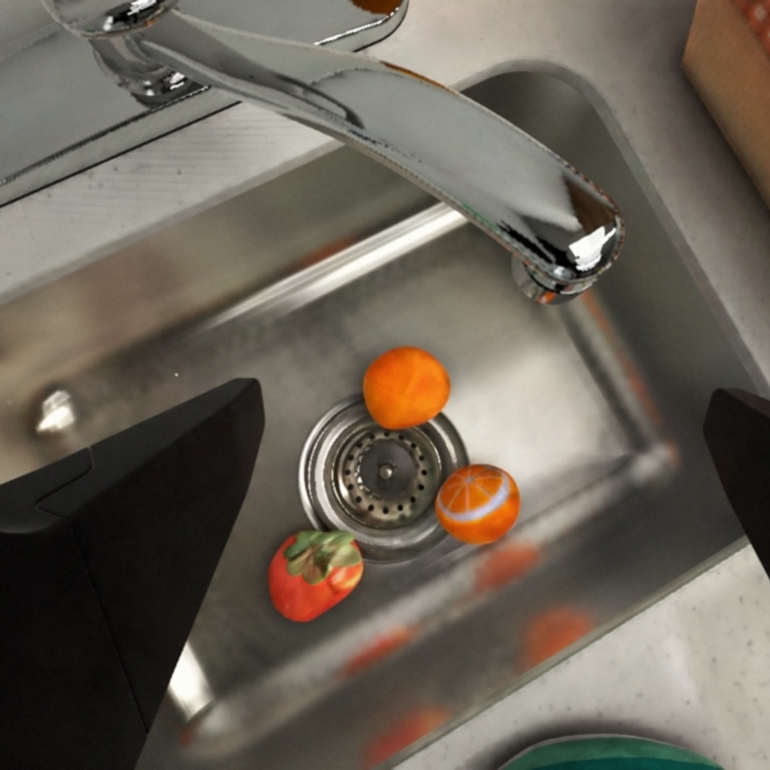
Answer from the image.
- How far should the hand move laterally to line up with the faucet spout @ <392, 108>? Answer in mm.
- left: 20mm
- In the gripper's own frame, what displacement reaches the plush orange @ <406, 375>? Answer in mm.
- left: 28mm, down: 109mm and forward: 225mm
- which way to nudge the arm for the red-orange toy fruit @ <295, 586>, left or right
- left
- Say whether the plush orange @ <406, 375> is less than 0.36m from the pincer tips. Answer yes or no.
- yes
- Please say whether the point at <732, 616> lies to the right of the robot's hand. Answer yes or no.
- yes
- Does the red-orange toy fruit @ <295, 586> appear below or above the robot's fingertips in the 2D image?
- below
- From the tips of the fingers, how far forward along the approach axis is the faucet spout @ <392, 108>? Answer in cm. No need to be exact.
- 6cm
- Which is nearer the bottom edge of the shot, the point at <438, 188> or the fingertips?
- the fingertips
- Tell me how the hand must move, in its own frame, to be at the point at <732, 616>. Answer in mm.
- right: 130mm, down: 167mm and forward: 90mm
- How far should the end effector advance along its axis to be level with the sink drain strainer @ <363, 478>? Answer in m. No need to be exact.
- 0.26m
